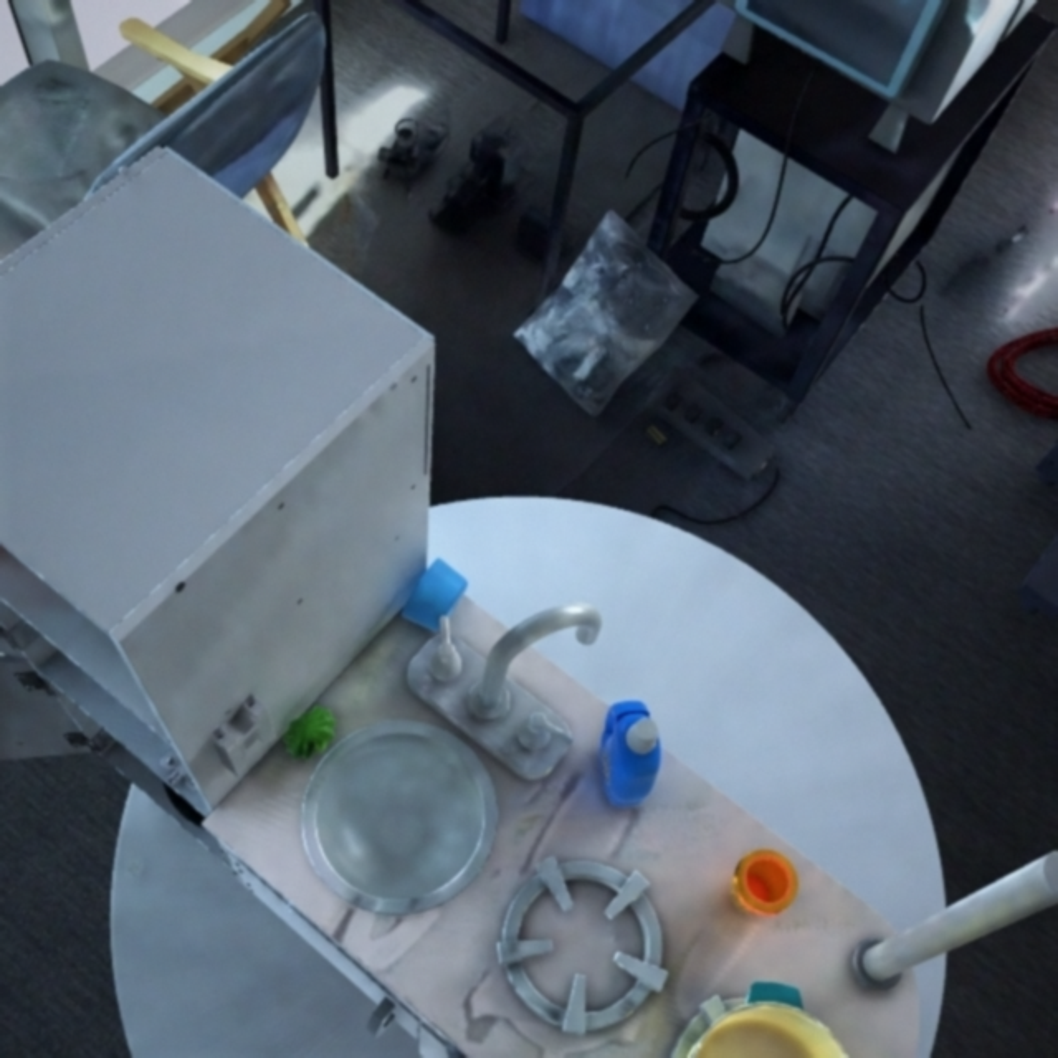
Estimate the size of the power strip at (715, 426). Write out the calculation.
Real size ≈ 28.7 cm
Edges: (659, 384), (765, 463)
Size in the image = √((765 − 659)² + (463 − 384)²) = 132 px
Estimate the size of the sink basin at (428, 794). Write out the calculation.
Real size ≈ 16.6 cm
Edges: (300, 818), (497, 818)
Size in the image = 497 − 300 = 197 px
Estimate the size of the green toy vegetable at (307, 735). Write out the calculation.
Real size ≈ 4.7 cm
Edges: (287, 750), (333, 717)
Size in the image = √((333 − 287)² + (750 − 717)²) = 57 px
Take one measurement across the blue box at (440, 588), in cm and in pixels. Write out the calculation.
Real size ≈ 5.8 cm
Edges: (418, 622), (454, 568)
Size in the image = √((454 − 418)² + (622 − 568)²) = 65 px
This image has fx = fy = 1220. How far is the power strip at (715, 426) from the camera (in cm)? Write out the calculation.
Distance from the camera = focal length × real size / size in the image = 1220 × 28.7 / 132 = 265.3 cm
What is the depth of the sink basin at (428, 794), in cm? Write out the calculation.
Distance from the camera = focal length × real size / size in the image = 1220 × 16.6 / 197 = 102.8 cm
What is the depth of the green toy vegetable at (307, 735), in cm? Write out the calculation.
Distance from the camera = focal length × real size / size in the image = 1220 × 4.7 / 57 = 100.6 cm
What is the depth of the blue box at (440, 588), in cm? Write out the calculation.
Distance from the camera = focal length × real size / size in the image = 1220 × 5.8 / 65 = 108.9 cm
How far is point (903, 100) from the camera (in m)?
2.007
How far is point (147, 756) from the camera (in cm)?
112.6
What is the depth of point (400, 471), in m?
0.900
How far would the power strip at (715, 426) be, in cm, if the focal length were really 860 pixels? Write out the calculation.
Distance from the camera = focal length × real size / size in the image = 860 × 28.7 / 132 = 187.0 cm
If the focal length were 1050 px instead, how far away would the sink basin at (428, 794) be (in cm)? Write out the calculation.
Distance from the camera = focal length × real size / size in the image = 1050 × 16.6 / 197 = 88.5 cm
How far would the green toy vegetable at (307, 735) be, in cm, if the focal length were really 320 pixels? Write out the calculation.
Distance from the camera = focal length × real size / size in the image = 320 × 4.7 / 57 = 26.4 cm
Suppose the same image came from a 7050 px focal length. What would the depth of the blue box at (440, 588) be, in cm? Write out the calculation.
Distance from the camera = focal length × real size / size in the image = 7050 × 5.8 / 65 = 629.1 cm
